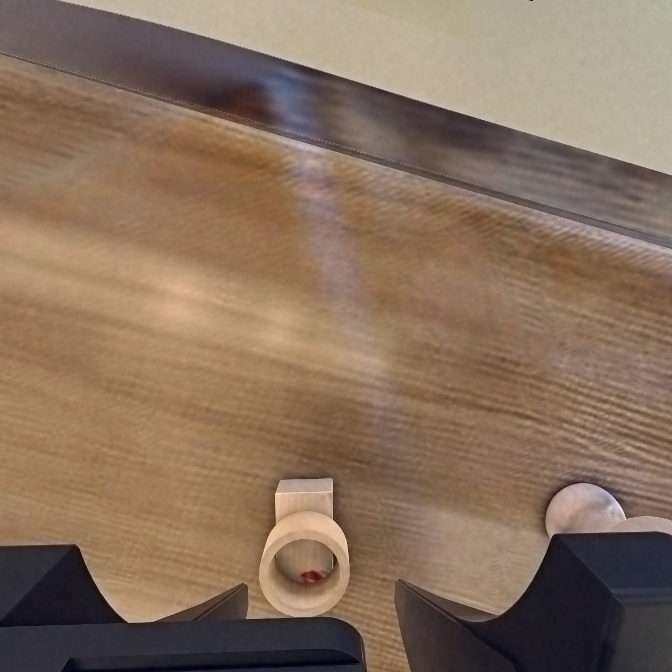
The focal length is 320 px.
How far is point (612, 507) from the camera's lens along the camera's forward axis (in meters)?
0.17

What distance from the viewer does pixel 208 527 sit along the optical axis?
0.573 ft

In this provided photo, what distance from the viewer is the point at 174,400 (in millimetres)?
172

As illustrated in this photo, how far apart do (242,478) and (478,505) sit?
0.438ft

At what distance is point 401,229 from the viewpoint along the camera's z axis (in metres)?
0.17

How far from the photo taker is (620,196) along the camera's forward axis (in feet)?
0.56

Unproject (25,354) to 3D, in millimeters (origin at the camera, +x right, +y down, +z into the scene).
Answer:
(-166, 10, 169)

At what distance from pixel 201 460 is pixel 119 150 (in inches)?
6.76

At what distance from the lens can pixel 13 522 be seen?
0.17 meters

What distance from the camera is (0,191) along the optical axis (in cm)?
16.7

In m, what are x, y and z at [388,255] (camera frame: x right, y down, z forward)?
(0.029, -0.044, 0.173)

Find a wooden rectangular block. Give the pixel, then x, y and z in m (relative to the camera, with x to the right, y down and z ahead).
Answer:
(312, 490), at (-0.012, 0.079, 0.162)

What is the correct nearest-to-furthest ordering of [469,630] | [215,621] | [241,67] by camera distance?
[215,621] < [469,630] < [241,67]

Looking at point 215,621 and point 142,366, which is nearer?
point 215,621

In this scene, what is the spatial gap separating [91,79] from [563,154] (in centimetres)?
25.3

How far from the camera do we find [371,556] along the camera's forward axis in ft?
0.58

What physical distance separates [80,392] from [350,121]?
0.20 meters
